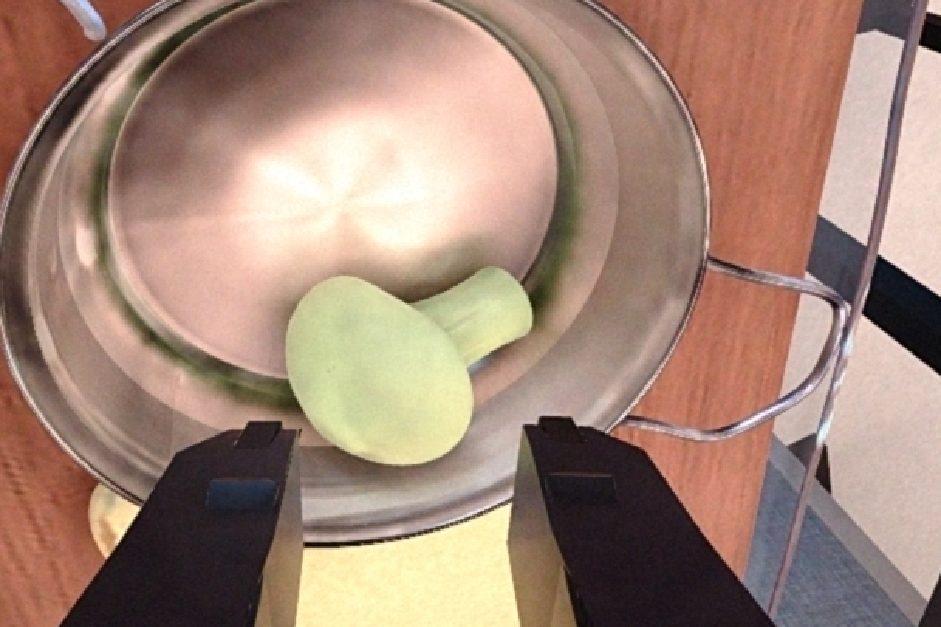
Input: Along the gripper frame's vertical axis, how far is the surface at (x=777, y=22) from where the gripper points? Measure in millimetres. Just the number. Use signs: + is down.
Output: -34
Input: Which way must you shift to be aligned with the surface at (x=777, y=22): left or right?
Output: right
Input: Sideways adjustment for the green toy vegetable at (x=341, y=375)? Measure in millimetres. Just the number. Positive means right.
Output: -9
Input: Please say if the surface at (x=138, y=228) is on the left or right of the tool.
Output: left
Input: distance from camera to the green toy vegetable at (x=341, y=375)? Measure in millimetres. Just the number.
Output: 117
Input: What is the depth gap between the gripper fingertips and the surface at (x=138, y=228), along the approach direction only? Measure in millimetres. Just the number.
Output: 45
